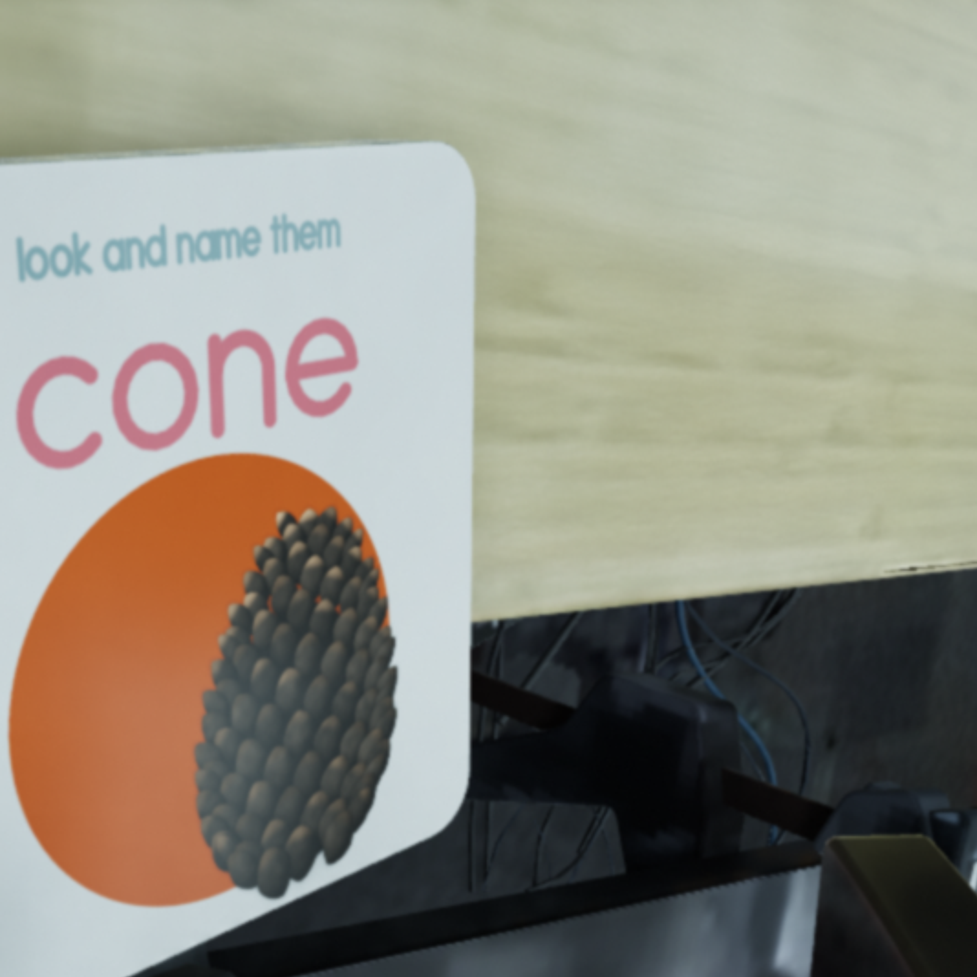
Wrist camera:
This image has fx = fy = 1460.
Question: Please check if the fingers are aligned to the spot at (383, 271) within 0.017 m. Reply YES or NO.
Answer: NO

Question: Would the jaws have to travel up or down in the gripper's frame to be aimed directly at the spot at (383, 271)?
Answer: It's up in the gripper's frame.

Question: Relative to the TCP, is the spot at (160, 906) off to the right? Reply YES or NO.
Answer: NO

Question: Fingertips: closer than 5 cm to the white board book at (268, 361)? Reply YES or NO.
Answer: NO

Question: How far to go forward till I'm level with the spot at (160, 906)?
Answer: The spot at (160, 906) is 0.060 m ahead.

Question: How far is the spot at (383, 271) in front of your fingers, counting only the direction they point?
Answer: I'd say 0.085 m.

